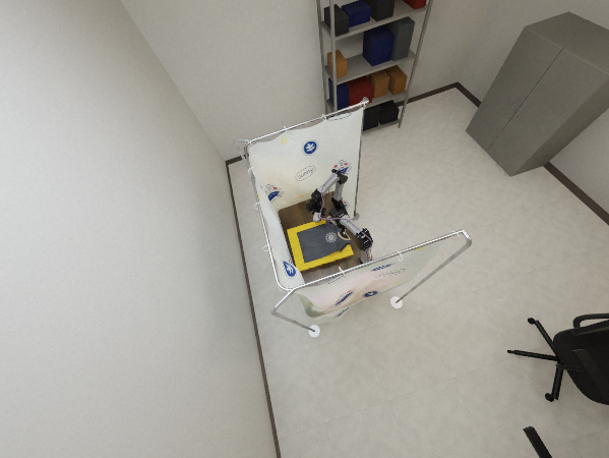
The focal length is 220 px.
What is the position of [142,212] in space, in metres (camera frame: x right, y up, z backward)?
(-0.916, 0.089, -1.287)

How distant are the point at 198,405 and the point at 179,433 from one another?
17.4cm

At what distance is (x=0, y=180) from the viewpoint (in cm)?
71.2

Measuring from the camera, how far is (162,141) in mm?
1798

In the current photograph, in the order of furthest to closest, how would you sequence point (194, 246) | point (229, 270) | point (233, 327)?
point (229, 270) > point (233, 327) > point (194, 246)

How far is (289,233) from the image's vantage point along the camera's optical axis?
1.897 meters

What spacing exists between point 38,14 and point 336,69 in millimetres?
2282

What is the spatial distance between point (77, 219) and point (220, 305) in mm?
1111

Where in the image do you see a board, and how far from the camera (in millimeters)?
(349, 251), 1734 millimeters

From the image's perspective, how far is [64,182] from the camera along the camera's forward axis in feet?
2.975

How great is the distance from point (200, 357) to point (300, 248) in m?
0.978

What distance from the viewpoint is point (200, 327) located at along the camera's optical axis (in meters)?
1.427

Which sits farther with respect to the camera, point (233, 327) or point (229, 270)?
point (229, 270)

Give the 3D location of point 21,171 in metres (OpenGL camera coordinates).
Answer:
(-0.952, 0.190, -0.777)

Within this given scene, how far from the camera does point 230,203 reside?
304.2 centimetres

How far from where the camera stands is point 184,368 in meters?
1.163

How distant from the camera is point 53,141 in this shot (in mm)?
925
